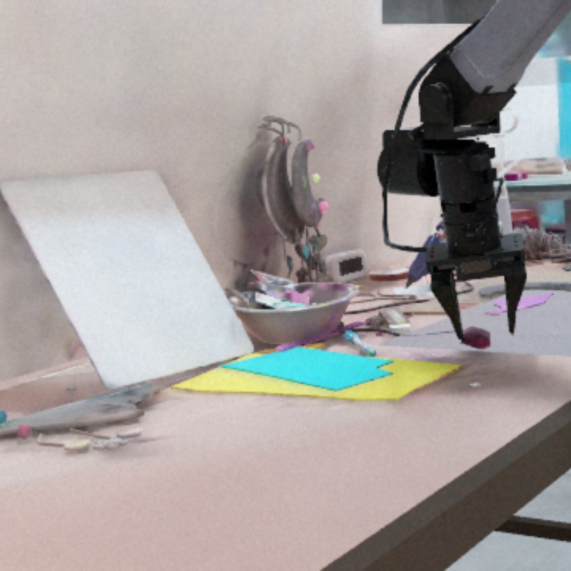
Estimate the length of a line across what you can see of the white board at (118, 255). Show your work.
Physical size ≈ 25.9 cm
Endpoints: (76, 176), (182, 372)
Apparent size = √((182 - 76)² + (372 - 176)²) = 223 px
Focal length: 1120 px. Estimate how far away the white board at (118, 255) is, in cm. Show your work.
Distance = focal length · physical size / apparent size = 1120 · 25.9 / 223 = 130.1 cm
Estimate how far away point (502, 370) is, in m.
1.13
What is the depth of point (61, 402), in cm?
115.6
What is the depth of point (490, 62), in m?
1.06
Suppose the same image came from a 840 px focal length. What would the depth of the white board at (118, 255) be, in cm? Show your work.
Distance = focal length · physical size / apparent size = 840 · 25.9 / 223 = 97.6 cm
